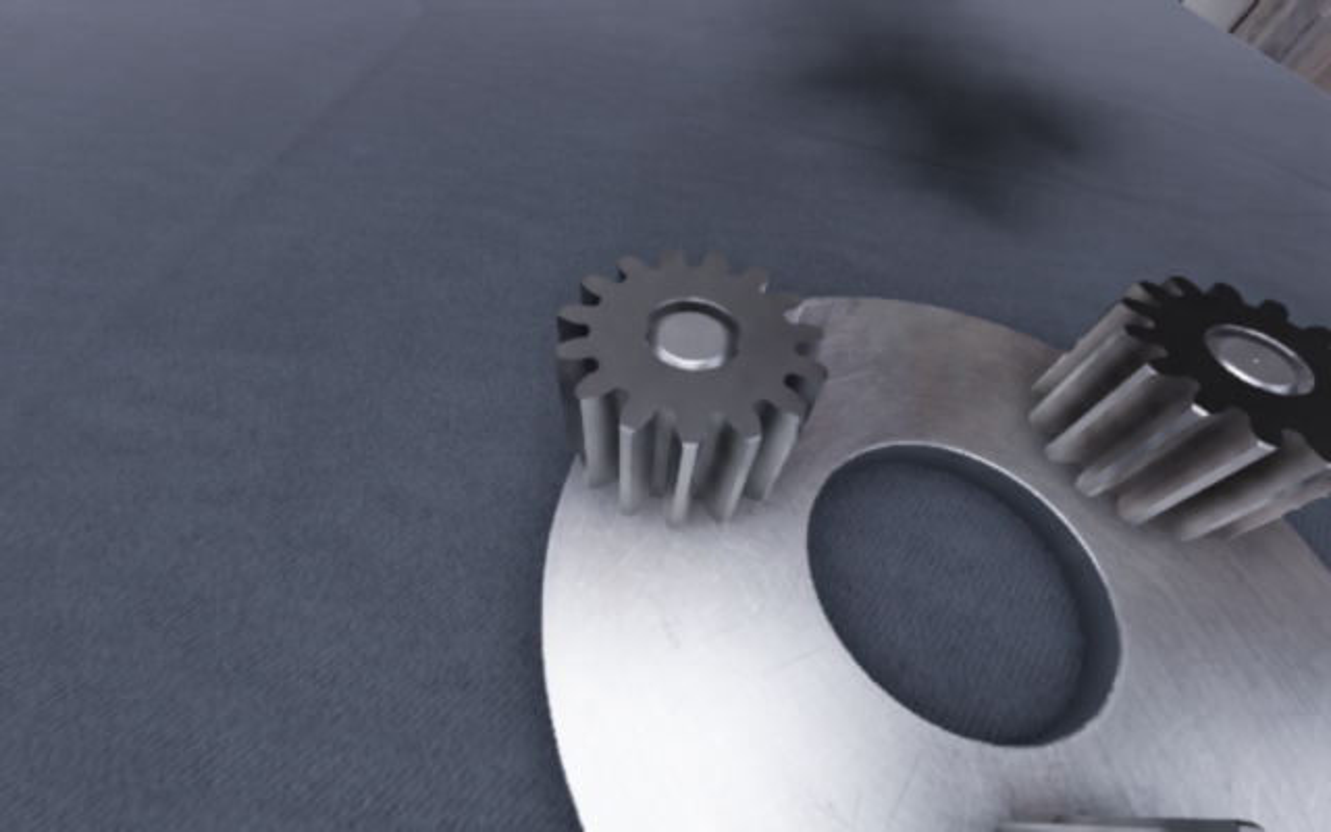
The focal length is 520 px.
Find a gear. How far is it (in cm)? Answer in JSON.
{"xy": [1215, 425], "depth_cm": 8.2}
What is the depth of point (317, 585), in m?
0.087
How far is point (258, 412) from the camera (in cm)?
10.6
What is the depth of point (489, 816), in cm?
7.1
